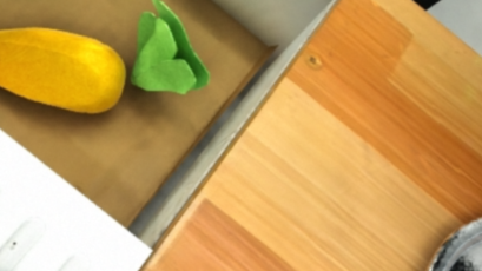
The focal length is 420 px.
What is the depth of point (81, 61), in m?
0.206
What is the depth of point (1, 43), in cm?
21.3
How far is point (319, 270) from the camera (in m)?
0.153
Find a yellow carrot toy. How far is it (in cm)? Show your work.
Location: (22, 59)
Edge pixels: (18, 95), (35, 28)
Span in the image = √((35 − 18)² + (95 − 28)²) = 69 px
Physical span ≈ 3.6 cm
Depth = focal length × physical span ÷ span in the image = 420 × 3.6 ÷ 69 = 21.9 cm
